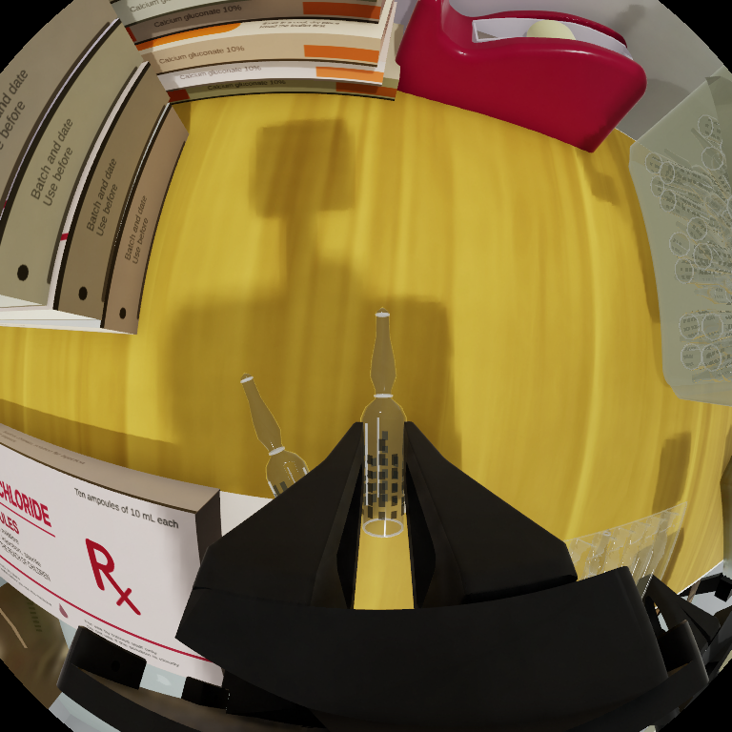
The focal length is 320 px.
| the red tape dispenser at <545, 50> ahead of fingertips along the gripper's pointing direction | 2.2 in |
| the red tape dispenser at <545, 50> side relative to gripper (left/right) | Right |
